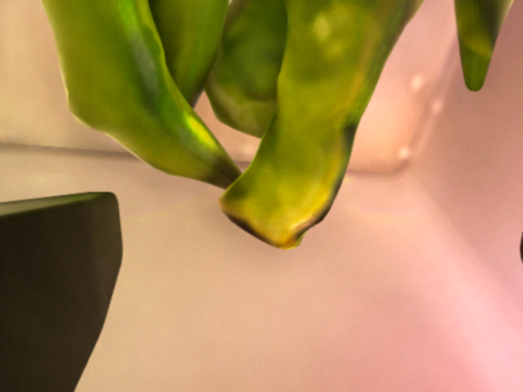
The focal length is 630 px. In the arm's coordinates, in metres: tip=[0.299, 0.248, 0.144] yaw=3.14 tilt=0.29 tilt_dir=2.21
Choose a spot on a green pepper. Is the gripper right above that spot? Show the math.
Green pepper: pixel (129, 86)
Going straight down, the gripper lands: above the image
Offset right in the image ≈ -0.030 m
Offset up in the image ≈ -0.029 m
Image right, in the arm's axes = (cos(yaw), sin(yaw)) = (cos(3.14), sin(3.14)) = (-1.000, 0.002)
Image up, in the arm's axes = (-sin(yaw), cos(yaw)) = (-0.002, -1.000)
Move = offset right × image right + offset up × image up = -0.030 × (-1.000, 0.002) + (-0.029) × (-0.002, -1.000) = (0.030, 0.029) m
Goal = tip + move = (0.299, 0.248) + (0.030, 0.029) = (0.329, 0.277) m
Distance to move = √(0.030² + 0.029²) = 0.042 m
Lined up (within 0.02 m)? 0.042 ≥ 0.02, so no
